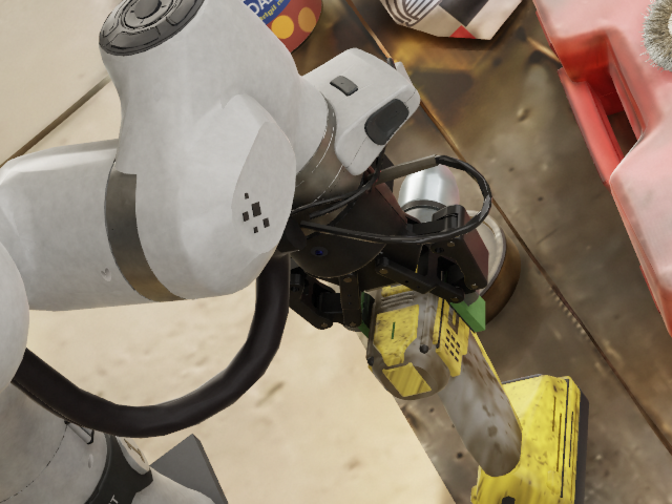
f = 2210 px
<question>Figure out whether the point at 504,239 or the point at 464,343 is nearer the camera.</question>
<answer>The point at 464,343, I think.</answer>
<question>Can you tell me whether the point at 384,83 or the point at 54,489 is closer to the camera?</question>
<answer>The nearer one is the point at 384,83.</answer>
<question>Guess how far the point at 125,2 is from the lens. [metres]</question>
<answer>Somewhere near 1.3 m.</answer>
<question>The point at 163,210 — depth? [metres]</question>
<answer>1.2 m from the camera.</answer>
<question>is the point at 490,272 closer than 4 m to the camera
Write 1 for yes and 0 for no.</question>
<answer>1</answer>
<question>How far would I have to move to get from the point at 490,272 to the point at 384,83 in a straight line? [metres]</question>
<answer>About 0.4 m, straight-line.</answer>
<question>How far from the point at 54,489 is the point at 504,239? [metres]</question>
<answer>0.4 m</answer>
